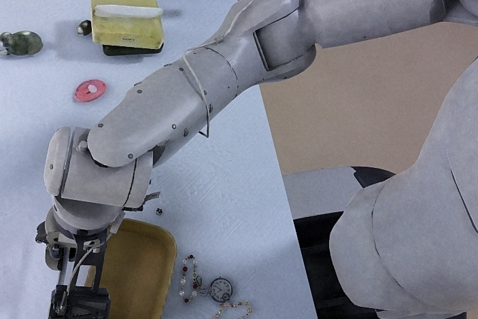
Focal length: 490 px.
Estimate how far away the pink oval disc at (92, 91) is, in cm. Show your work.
True size ≈ 5.3 cm
Opposite edges: (76, 91), (106, 91)
Size in the image = 106 - 76 = 30 px
Depth = focal length * true size / size in the image = 490 * 5.3 / 30 = 86.6 cm
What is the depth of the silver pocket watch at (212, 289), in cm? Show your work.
True size ≈ 5.4 cm
Opposite edges: (201, 289), (232, 290)
Size in the image = sqrt((232 - 201)^2 + (290 - 289)^2) = 31 px
Depth = focal length * true size / size in the image = 490 * 5.4 / 31 = 85.4 cm
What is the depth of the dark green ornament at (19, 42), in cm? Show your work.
True size ≈ 7.2 cm
Opposite edges: (0, 43), (42, 42)
Size in the image = sqrt((42 - 0)^2 + (43 - 42)^2) = 42 px
Depth = focal length * true size / size in the image = 490 * 7.2 / 42 = 84.0 cm
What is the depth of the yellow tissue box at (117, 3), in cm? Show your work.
True size ≈ 12.3 cm
Opposite edges: (90, 5), (156, 2)
Size in the image = sqrt((156 - 90)^2 + (5 - 2)^2) = 66 px
Depth = focal length * true size / size in the image = 490 * 12.3 / 66 = 91.3 cm
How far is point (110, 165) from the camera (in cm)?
47.1
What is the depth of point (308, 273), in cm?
137.1
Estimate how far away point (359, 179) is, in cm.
145.4
